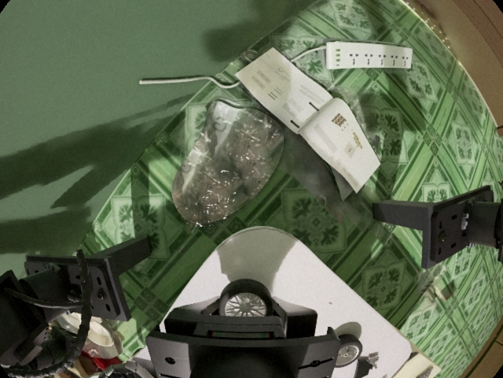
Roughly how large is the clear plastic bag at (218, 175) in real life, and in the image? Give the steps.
Actual size ≈ 29.3 cm
Opposite edges: (201, 226), (243, 102)
Apparent size = sqrt((243 - 201)^2 + (226 - 102)^2) = 131 px
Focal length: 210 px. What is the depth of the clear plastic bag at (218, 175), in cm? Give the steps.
Depth = focal length * actual size / apparent size = 210 * 29.3 / 131 = 47.0 cm
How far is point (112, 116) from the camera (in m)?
0.290
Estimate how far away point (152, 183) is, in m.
0.463
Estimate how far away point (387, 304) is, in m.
0.470
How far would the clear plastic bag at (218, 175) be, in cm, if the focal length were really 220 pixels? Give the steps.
Depth = focal length * actual size / apparent size = 220 * 29.3 / 131 = 49.2 cm
